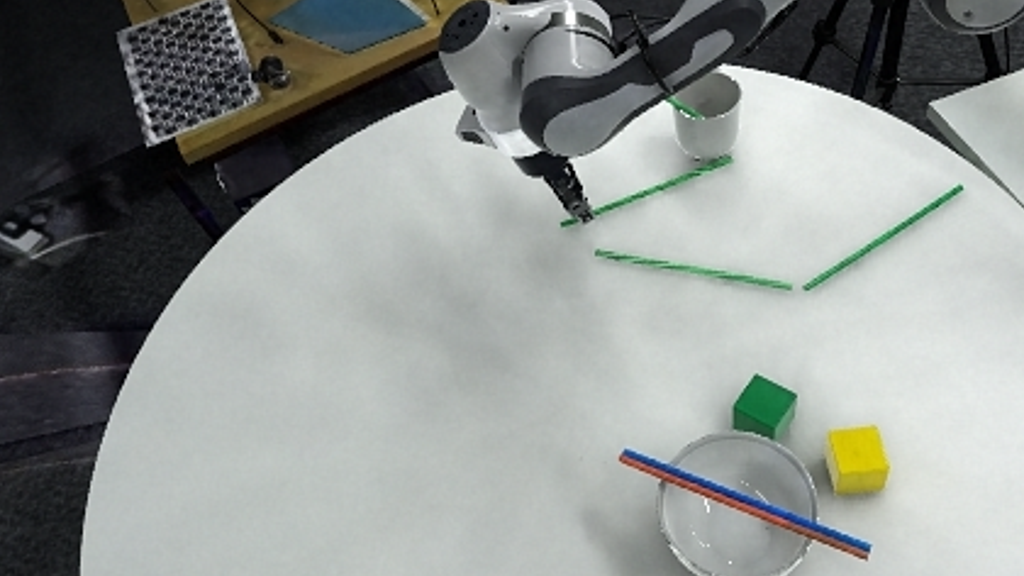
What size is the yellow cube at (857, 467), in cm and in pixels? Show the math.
Physical span ≈ 6.7 cm
Opposite edges: (853, 427), (860, 492)
Apparent span = √((860 - 853)² + (492 - 427)²) = 65 px
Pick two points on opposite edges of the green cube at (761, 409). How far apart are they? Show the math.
Physical span ≈ 6.1 cm
Opposite edges: (739, 398), (789, 424)
Apparent span = √((789 - 739)² + (424 - 398)²) = 56 px
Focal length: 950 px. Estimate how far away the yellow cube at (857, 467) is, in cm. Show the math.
Distance from the camera = focal length × physical span / apparent span = 950 × 6.7 / 65 = 97.9 cm
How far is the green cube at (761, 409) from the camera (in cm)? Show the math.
Distance from the camera = focal length × physical span / apparent span = 950 × 6.1 / 56 = 103.5 cm
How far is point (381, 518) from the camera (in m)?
1.056
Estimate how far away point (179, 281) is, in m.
2.350
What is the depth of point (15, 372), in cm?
226.4
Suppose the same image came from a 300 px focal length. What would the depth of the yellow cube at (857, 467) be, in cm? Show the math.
Distance from the camera = focal length × physical span / apparent span = 300 × 6.7 / 65 = 30.9 cm
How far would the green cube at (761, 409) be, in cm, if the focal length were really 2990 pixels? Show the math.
Distance from the camera = focal length × physical span / apparent span = 2990 × 6.1 / 56 = 325.7 cm
